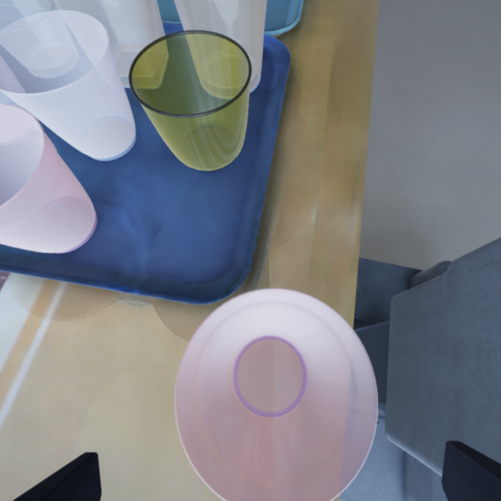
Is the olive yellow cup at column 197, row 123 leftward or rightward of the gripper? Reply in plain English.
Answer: Left, no doubt.
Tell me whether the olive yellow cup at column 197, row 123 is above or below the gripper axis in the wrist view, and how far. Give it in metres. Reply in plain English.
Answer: Around 0.111 meters up, I think.
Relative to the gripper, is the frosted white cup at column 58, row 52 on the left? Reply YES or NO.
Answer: YES
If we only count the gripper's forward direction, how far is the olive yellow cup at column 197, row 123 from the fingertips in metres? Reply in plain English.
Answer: 0.106 meters forward.
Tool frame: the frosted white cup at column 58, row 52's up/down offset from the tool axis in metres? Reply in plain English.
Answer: Jog 0.170 meters up.
